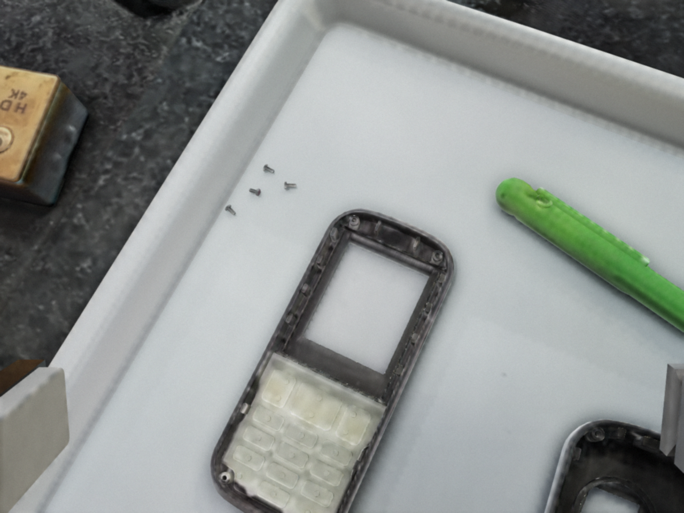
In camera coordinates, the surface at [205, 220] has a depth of 23.4 centimeters.
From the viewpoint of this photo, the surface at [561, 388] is 20.9 centimeters away.
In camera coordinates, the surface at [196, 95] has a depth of 25.7 centimeters.
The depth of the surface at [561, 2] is 25.4 centimeters.
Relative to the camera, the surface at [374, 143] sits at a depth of 24.0 centimeters.
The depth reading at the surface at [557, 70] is 23.0 centimeters.
